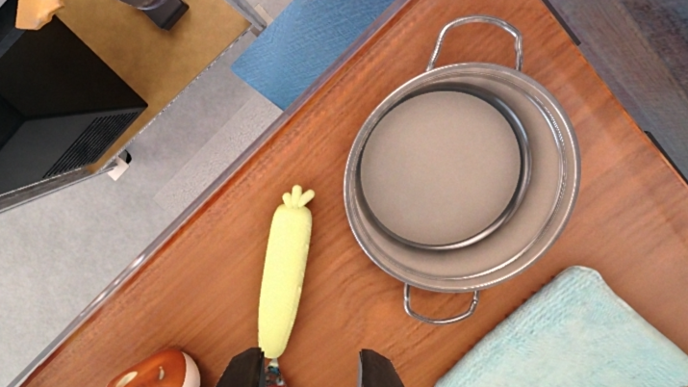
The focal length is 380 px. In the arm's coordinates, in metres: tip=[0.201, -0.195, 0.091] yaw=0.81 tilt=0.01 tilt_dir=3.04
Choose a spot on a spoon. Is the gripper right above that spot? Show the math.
Spoon: pixel (279, 326)
Going straight down, the gripper lands at: (315, 290)
Offset right in the image ≈ -0.018 m
Offset up in the image ≈ -0.013 m
Image right, in the arm's axes = (cos(yaw), sin(yaw)) = (cos(0.81), sin(0.81)) = (0.689, 0.724)
Image up, in the arm's axes = (-sin(yaw), cos(yaw)) = (-0.724, 0.689)
Move = offset right × image right + offset up × image up = -0.018 × (0.689, 0.724) + (-0.013) × (-0.724, 0.689) = (-0.003, -0.022) m
New position = tip + move = (0.201, -0.195) + (-0.003, -0.022) = (0.198, -0.217) m
Distance to move = √((-0.003)² + (-0.022)²) = 0.022 m
Lined up (within 0.02 m)? 0.022 ≥ 0.02, so no
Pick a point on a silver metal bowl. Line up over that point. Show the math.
Silver metal bowl: pixel (440, 219)
Going straight down, the gripper lands at: (315, 290)
Offset right in the image ≈ 0.065 m
Offset up in the image ≈ 0.041 m
Image right, in the arm's axes = (cos(yaw), sin(yaw)) = (cos(0.81), sin(0.81)) = (0.689, 0.724)
Image up, in the arm's axes = (-sin(yaw), cos(yaw)) = (-0.724, 0.689)
Move = offset right × image right + offset up × image up = 0.065 × (0.689, 0.724) + 0.041 × (-0.724, 0.689) = (0.015, 0.075) m
New position = tip + move = (0.201, -0.195) + (0.015, 0.075) = (0.216, -0.120) m
Distance to move = √(0.015² + 0.075²) = 0.076 m
Already lined up (within 0.02 m)? 0.076 ≥ 0.02, so no
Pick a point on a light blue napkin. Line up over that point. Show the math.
Light blue napkin: pixel (548, 385)
Going straight down, the gripper lands at: (315, 290)
Offset right in the image ≈ 0.127 m
Offset up in the image ≈ -0.053 m
Image right, in the arm's axes = (cos(yaw), sin(yaw)) = (cos(0.81), sin(0.81)) = (0.689, 0.724)
Image up, in the arm's axes = (-sin(yaw), cos(yaw)) = (-0.724, 0.689)
Move = offset right × image right + offset up × image up = 0.127 × (0.689, 0.724) + (-0.053) × (-0.724, 0.689) = (0.126, 0.055) m
New position = tip + move = (0.201, -0.195) + (0.126, 0.055) = (0.327, -0.140) m
Distance to move = √(0.126² + 0.055²) = 0.137 m
Already lined up (within 0.02 m)? 0.137 ≥ 0.02, so no
